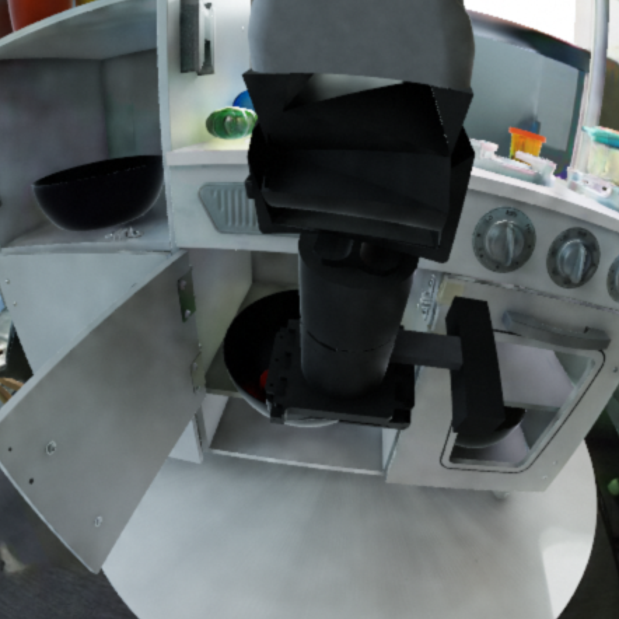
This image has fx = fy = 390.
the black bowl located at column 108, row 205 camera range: 356 millimetres
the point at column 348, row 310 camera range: 172 millimetres
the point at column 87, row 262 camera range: 342 millimetres
